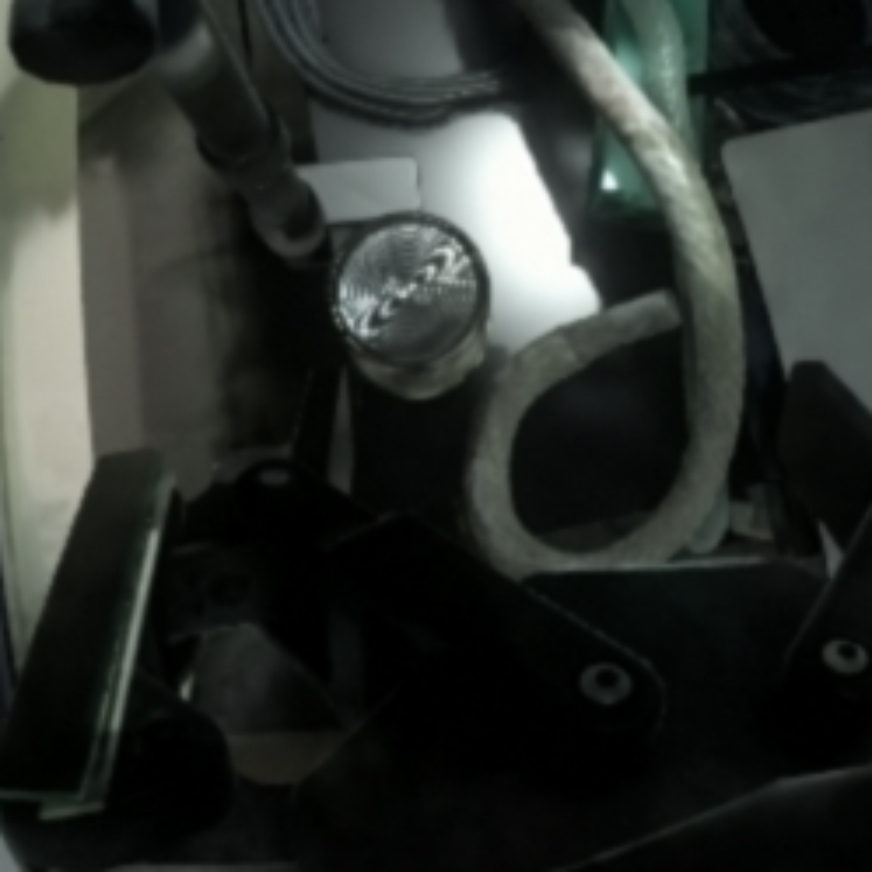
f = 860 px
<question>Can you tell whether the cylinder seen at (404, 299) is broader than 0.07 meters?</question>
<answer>No</answer>
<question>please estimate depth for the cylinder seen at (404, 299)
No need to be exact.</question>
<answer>0.29 meters</answer>
